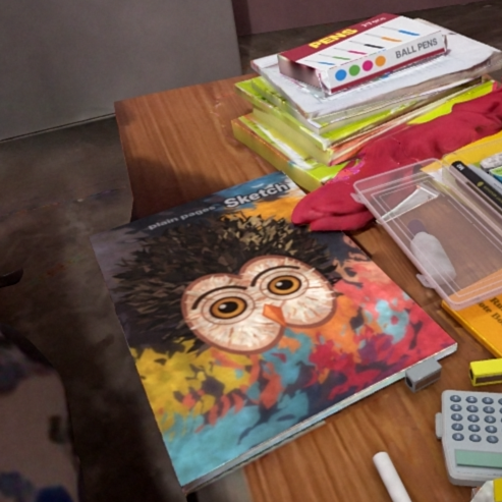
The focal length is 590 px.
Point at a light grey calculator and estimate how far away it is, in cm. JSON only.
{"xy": [491, 442], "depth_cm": 33.0}
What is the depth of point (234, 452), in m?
0.337
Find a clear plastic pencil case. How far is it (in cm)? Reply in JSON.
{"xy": [422, 200], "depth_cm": 48.4}
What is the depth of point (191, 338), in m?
0.409
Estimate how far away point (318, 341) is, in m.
0.400
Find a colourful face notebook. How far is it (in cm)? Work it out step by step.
Position in the image: (238, 342)
Edge pixels: (135, 365), (383, 272)
Size in the image = sqrt((383 - 135)**2 + (365 - 272)**2) = 265 px
Physical size ~ 19.0 cm
Distance = focal length * physical size / size in the image = 590 * 19.0 / 265 = 42.3 cm
